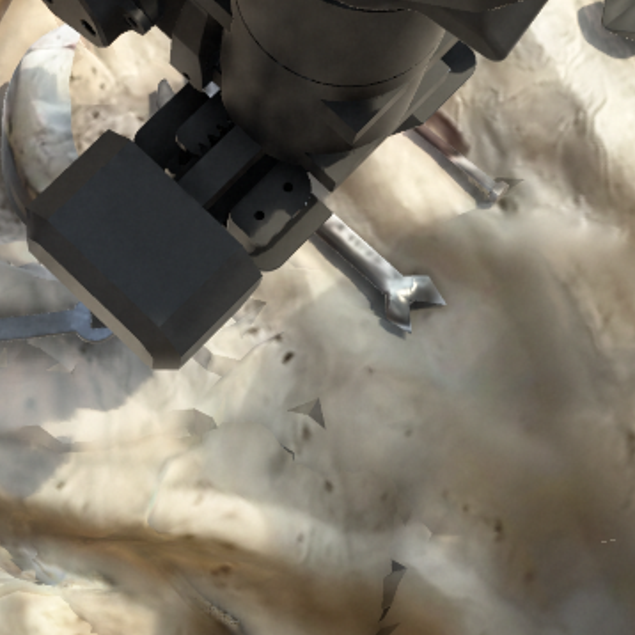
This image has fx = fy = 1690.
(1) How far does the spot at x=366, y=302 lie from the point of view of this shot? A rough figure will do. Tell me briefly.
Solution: It's roughly 23 inches from the lens.
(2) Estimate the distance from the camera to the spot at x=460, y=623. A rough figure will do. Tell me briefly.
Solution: Depth: 22 inches.
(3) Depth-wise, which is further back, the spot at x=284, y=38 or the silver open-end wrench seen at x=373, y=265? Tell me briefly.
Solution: Looks like the silver open-end wrench seen at x=373, y=265.
